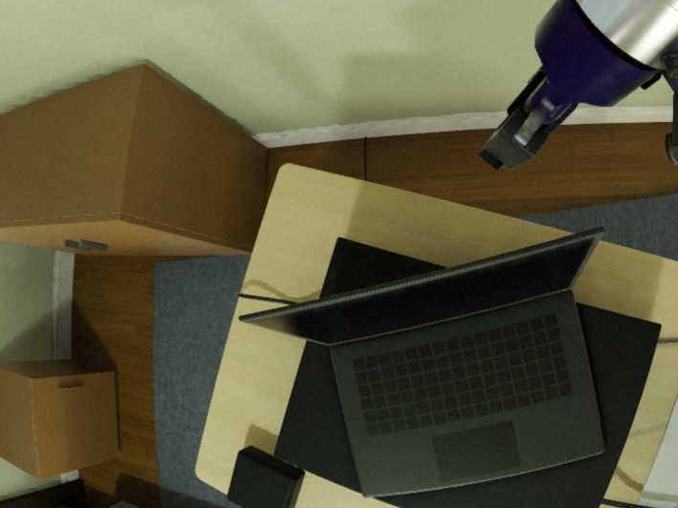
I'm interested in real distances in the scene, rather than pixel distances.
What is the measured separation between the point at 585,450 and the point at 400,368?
27.7 cm

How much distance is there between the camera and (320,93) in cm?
142.1

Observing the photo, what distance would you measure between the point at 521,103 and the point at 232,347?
0.67m

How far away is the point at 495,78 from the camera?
4.112 feet

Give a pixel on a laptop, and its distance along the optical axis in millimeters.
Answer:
(400,434), 593 millimeters

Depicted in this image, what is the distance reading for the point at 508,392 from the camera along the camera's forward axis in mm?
553

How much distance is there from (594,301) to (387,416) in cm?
35.1

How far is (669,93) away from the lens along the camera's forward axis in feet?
3.91

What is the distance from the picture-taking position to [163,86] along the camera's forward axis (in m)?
1.24

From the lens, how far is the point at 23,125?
1.34 metres

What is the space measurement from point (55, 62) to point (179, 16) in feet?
1.65

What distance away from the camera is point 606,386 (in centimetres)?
52.4

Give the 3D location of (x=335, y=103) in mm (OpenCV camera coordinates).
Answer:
(-17, -504, 1492)

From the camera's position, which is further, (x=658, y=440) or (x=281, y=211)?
(x=281, y=211)

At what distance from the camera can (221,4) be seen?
935 millimetres

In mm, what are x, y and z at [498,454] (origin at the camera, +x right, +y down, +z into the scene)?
(205, 269, 547)

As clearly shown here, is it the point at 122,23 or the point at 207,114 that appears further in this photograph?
the point at 207,114

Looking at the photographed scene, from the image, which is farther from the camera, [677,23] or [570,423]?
[570,423]
